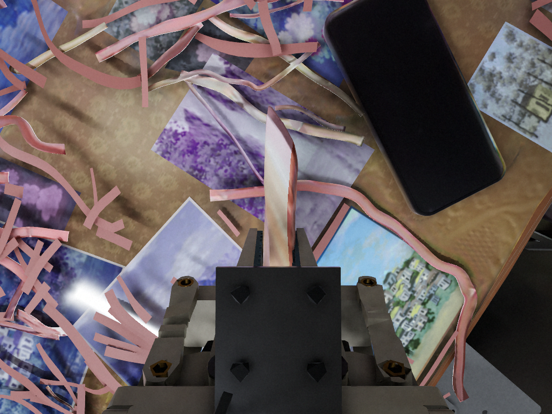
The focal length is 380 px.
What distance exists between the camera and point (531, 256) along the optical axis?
1.086m

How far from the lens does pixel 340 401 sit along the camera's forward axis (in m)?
0.080

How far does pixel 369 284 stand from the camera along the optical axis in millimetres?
146

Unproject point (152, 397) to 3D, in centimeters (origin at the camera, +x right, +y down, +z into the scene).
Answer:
(-2.9, 4.5, 9.0)

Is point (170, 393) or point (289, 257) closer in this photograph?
point (170, 393)

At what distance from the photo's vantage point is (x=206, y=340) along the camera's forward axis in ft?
0.487

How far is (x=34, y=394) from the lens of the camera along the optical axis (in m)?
0.321

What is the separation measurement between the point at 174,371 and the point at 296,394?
0.041 m

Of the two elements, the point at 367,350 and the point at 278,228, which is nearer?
the point at 367,350

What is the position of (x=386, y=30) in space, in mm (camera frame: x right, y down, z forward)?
(86, -137, 292)

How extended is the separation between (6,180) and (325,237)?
0.259 metres

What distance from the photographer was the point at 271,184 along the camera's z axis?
0.624ft

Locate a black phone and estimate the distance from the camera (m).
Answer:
(387, 80), 0.294 m

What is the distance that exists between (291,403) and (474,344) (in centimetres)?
122.8

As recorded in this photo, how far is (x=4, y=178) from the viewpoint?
0.297 m

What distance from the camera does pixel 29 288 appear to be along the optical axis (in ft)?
0.976

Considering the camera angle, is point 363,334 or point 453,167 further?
point 453,167

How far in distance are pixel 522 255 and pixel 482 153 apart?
97.7 cm

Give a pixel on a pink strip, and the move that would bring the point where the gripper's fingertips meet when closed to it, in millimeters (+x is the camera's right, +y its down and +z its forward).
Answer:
(364, 202), offset (73, -26, 107)
